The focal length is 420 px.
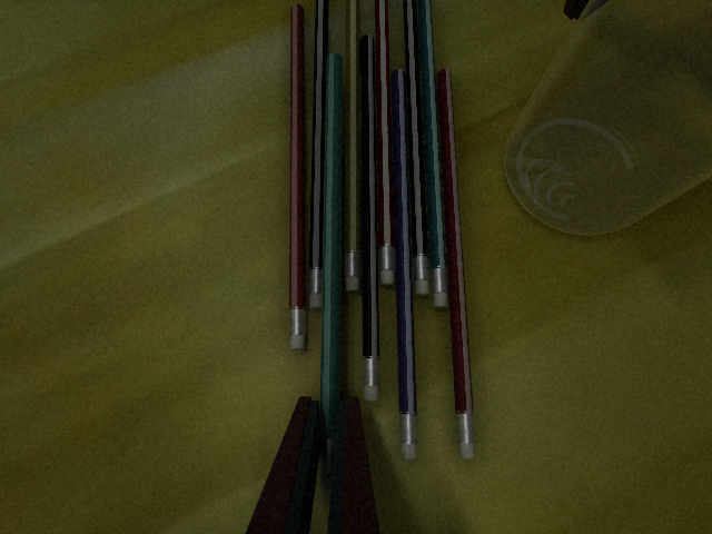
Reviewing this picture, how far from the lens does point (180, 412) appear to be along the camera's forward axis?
176 millimetres

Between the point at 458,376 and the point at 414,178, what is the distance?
3.58 inches

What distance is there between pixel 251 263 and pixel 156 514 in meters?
0.108

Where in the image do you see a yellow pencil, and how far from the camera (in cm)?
(353, 213), 19.2 cm

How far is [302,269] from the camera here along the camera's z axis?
185 mm

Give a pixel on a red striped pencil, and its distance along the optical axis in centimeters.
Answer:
(384, 102), 20.7 centimeters

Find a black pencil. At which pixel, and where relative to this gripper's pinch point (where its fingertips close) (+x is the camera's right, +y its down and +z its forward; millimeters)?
(371, 268), offset (16, -56, 36)

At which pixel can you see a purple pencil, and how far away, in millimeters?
[406, 333], 177 millimeters

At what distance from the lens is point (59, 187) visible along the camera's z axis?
8.05 inches

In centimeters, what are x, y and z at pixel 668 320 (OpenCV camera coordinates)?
(13.7, 2.4, 18.5)

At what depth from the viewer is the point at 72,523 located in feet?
0.541

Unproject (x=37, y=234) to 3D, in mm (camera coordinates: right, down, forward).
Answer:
(-150, -15, 198)

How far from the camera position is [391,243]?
0.187 meters

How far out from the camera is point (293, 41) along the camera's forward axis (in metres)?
0.218

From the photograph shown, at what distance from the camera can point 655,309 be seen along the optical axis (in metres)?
0.186

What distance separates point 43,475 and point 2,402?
37 millimetres

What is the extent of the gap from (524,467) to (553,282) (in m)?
0.080

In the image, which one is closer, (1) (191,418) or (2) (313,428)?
(2) (313,428)

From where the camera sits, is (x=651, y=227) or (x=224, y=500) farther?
(x=651, y=227)

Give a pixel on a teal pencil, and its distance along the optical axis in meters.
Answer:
(327, 377), 0.153 meters

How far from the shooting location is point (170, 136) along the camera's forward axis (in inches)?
8.34
